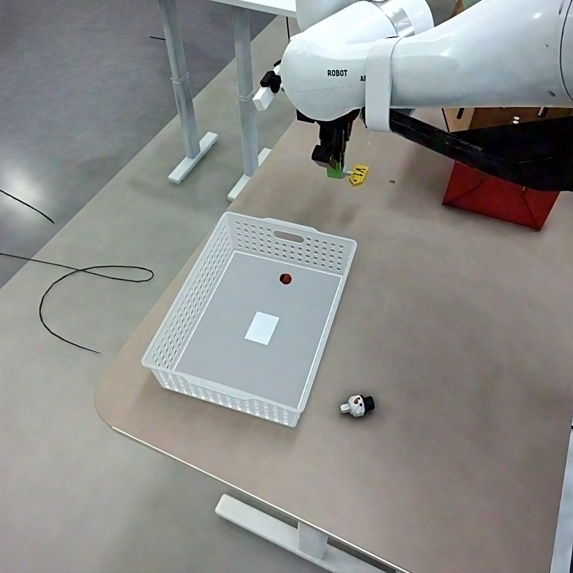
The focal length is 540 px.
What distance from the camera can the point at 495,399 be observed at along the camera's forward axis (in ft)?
2.354

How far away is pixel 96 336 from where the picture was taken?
74.06 inches

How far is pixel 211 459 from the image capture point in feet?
2.193

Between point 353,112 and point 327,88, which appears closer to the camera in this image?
point 327,88

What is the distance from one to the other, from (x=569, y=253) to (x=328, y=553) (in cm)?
98.8

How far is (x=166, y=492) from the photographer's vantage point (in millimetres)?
1549

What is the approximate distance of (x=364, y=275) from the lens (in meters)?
0.849

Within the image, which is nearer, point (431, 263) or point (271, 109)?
point (431, 263)

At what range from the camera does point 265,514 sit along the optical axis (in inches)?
58.02

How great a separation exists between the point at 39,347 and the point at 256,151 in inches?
45.11

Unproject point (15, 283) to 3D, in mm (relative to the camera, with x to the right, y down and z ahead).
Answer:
(-1022, -12, 2029)

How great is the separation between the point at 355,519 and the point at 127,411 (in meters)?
0.320

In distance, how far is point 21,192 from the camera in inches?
92.13

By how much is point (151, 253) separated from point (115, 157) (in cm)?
64.5

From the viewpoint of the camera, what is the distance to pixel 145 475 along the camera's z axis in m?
1.580

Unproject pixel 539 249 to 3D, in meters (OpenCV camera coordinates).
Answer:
(0.414, -0.060, 0.881)

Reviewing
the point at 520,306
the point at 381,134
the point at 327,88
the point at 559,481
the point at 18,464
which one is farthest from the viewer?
the point at 18,464
